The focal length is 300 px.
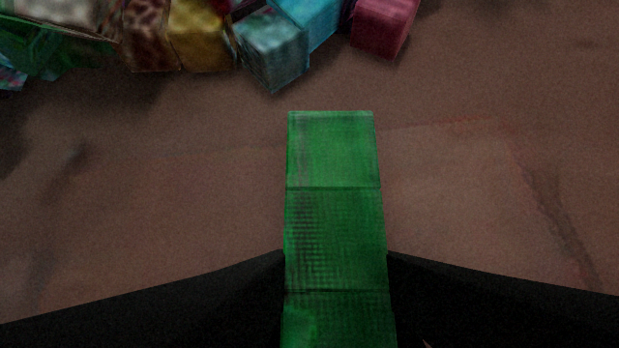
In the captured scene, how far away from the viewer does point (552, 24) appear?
132 millimetres

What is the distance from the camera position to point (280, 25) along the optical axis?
105 millimetres

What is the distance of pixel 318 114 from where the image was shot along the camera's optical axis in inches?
2.74

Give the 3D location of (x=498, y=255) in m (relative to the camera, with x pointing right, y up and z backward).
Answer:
(0.059, -0.025, -0.093)

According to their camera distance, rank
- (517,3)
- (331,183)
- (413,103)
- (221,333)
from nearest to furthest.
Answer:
(221,333), (331,183), (413,103), (517,3)

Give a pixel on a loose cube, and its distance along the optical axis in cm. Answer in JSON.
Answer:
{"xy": [289, 55], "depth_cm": 10.7}

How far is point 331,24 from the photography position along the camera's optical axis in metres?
0.115

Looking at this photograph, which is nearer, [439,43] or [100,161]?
[100,161]

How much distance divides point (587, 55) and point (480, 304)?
0.502ft

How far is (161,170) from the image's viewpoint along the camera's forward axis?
105 millimetres

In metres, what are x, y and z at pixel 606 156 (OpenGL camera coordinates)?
(0.106, 0.006, -0.106)

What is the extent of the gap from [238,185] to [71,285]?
0.188 ft

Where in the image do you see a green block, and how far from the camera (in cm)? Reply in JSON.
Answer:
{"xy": [343, 286], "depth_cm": 5.5}

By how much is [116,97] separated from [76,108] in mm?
15

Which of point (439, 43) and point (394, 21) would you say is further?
point (439, 43)

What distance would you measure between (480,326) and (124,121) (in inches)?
4.96

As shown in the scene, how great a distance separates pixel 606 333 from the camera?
0.017m

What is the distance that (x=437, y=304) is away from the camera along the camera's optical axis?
0.036 meters

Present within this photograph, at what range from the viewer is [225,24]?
0.109m
